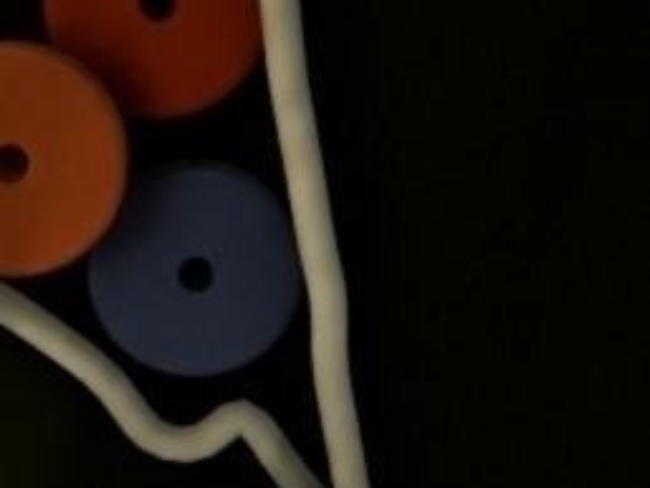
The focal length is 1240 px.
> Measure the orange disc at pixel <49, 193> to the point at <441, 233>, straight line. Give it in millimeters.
~72 millimetres
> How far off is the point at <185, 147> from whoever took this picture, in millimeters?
~216 millimetres
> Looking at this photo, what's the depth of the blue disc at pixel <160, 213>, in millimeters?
~207 millimetres
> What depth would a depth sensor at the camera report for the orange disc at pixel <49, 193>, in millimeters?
~193 millimetres
